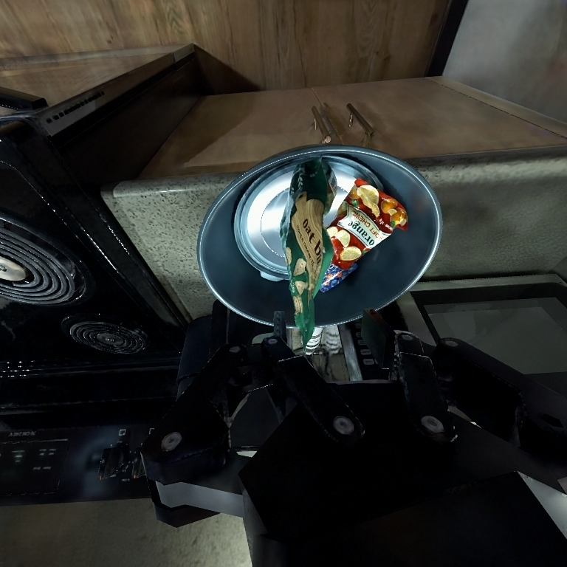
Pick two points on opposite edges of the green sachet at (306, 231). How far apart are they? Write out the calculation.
Real span ≈ 19.8 cm
Edge pixels: (301, 333), (311, 160)
Span in the image = √((311 - 301)² + (333 - 160)²) = 173 px
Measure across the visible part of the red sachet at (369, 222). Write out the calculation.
Real span ≈ 13.2 cm
Edge pixels: (341, 269), (387, 194)
Span in the image = √((387 - 341)² + (269 - 194)²) = 88 px
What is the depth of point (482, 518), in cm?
3.4
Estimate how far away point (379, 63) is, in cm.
90.2
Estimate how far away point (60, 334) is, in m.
0.546
